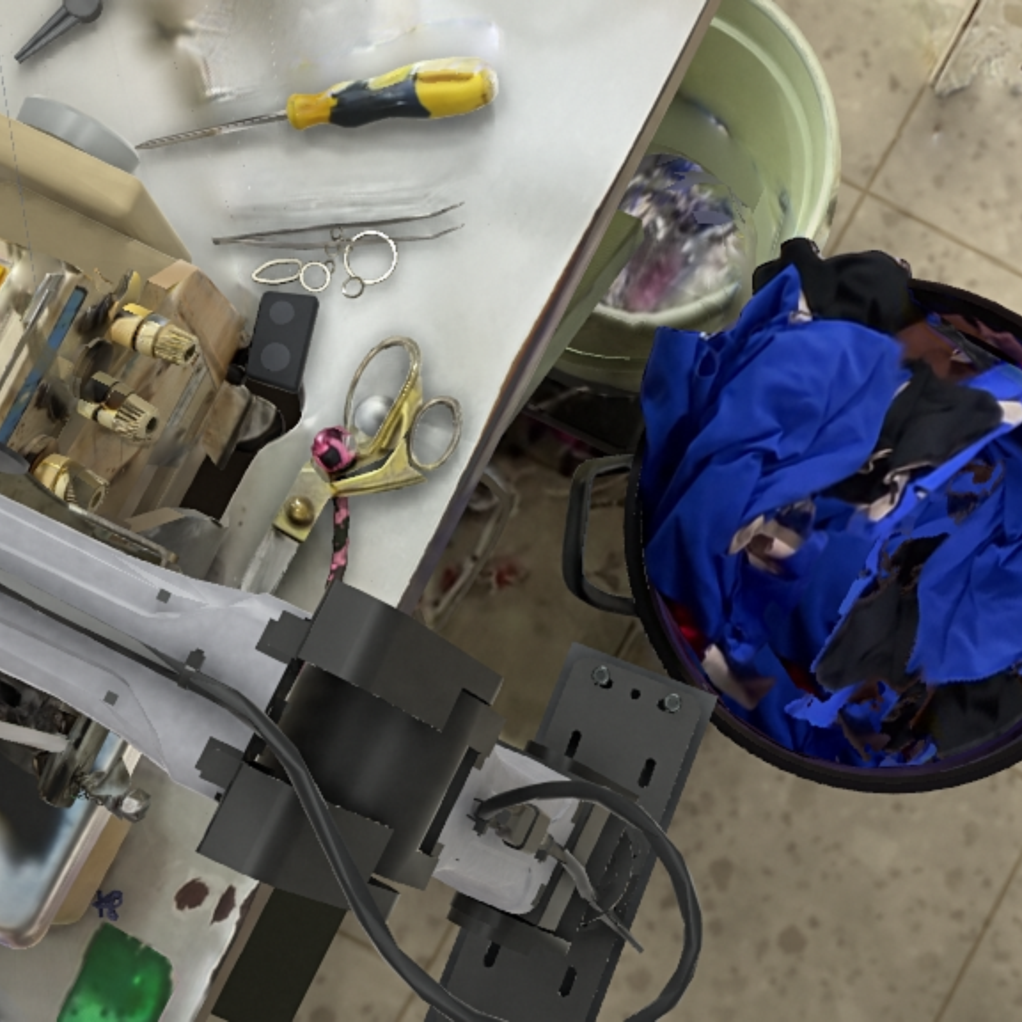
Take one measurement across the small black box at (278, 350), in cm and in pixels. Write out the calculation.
Real size ≈ 5.1 cm
Edge pixels: (270, 386), (292, 293)
Size in the image = √((292 - 270)² + (386 - 293)²) = 96 px
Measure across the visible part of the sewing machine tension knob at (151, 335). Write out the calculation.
Real size ≈ 3.8 cm
Edge pixels: (113, 316), (194, 356)
Size in the image = √((194 - 113)² + (356 - 316)²) = 90 px
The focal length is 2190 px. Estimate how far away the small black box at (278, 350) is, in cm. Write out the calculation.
Distance = focal length × real size / size in the image = 2190 × 5.1 / 96 = 116.3 cm
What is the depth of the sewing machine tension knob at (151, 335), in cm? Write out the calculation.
Distance = focal length × real size / size in the image = 2190 × 3.8 / 90 = 92.5 cm
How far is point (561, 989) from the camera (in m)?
1.094
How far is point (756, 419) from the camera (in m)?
1.480
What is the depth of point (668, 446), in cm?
149.7
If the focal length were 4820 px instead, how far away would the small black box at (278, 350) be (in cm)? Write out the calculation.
Distance = focal length × real size / size in the image = 4820 × 5.1 / 96 = 256.1 cm
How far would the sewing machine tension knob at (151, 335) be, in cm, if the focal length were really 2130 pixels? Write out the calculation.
Distance = focal length × real size / size in the image = 2130 × 3.8 / 90 = 89.9 cm
